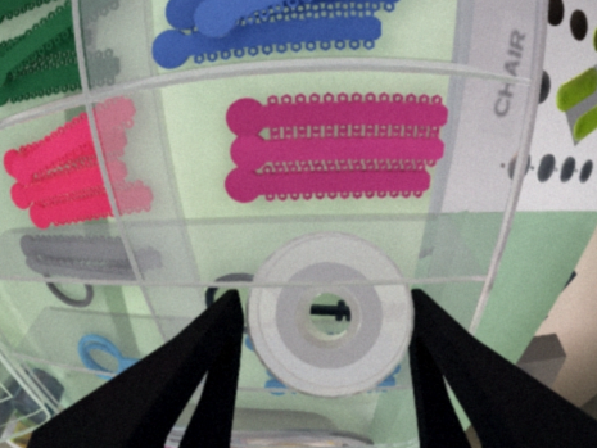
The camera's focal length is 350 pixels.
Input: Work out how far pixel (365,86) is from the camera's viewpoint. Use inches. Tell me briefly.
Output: 3.4 in, roughly.
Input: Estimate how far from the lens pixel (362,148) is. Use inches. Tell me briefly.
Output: It's roughly 3.6 in from the lens.
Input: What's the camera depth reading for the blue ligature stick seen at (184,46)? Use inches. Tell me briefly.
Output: Maybe 3.1 in.
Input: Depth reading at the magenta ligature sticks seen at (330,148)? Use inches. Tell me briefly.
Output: Roughly 3.6 in from the viewpoint.
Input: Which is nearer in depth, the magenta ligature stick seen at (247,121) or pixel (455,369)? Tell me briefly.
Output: That's pixel (455,369).
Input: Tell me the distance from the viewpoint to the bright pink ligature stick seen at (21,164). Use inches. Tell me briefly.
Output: It's roughly 3.7 in from the lens.
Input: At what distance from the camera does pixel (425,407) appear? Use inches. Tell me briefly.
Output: Roughly 3.3 in from the viewpoint.
